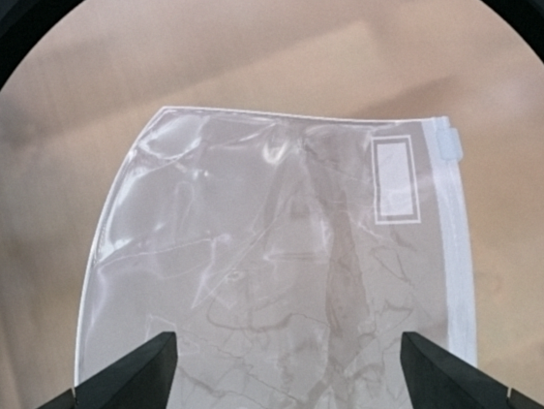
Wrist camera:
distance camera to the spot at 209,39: 211 mm.
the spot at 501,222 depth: 190 mm.
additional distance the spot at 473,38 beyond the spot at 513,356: 30 mm.
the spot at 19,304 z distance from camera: 188 mm.
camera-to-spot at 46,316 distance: 187 mm.
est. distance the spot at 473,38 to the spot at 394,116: 60 mm.
